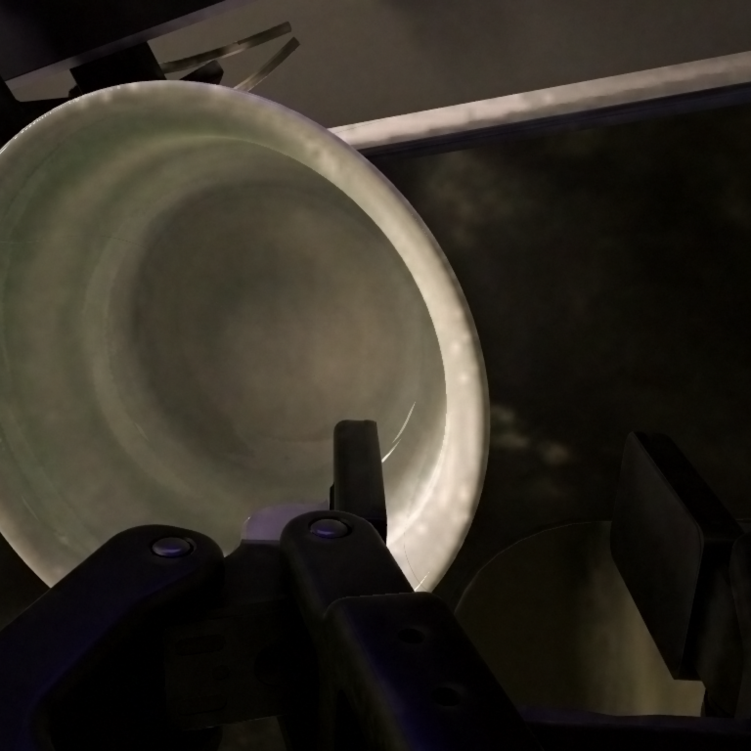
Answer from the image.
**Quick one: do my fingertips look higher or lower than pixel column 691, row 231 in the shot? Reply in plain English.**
The fingertips are lower in the shot.

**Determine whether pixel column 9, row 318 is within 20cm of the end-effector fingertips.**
Yes

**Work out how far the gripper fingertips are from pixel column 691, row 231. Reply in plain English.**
The gap between the jaw tips and pixel column 691, row 231 is about 0.072m.

